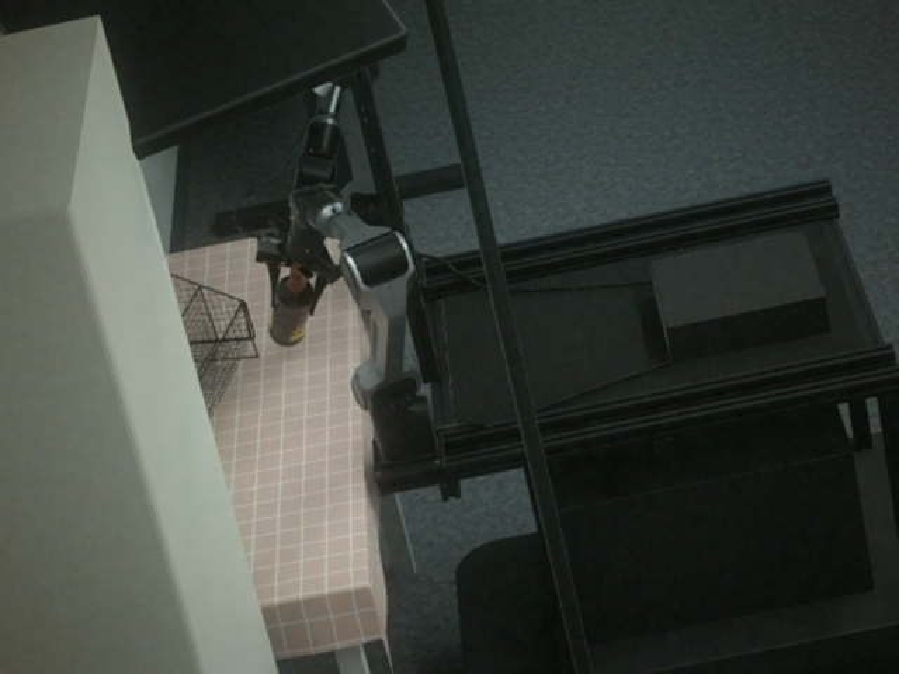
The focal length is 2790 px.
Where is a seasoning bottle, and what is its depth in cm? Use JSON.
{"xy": [292, 299], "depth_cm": 453.2}
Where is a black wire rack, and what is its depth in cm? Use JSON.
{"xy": [191, 343], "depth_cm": 461.8}
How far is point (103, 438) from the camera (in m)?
3.180
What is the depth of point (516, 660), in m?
4.784
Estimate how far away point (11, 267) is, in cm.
306.7
